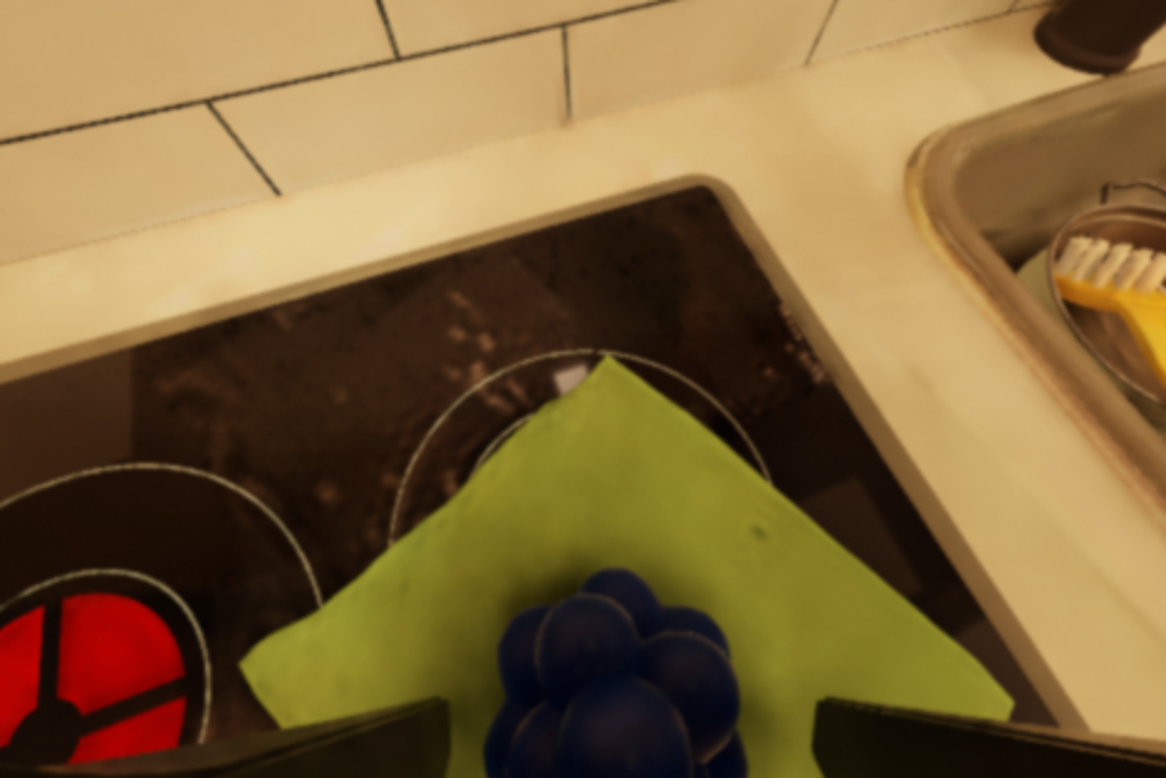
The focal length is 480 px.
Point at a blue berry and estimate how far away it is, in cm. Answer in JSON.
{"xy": [620, 764], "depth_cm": 5.9}
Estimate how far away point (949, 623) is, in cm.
10.3
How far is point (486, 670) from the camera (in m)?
0.096
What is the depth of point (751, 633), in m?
0.099
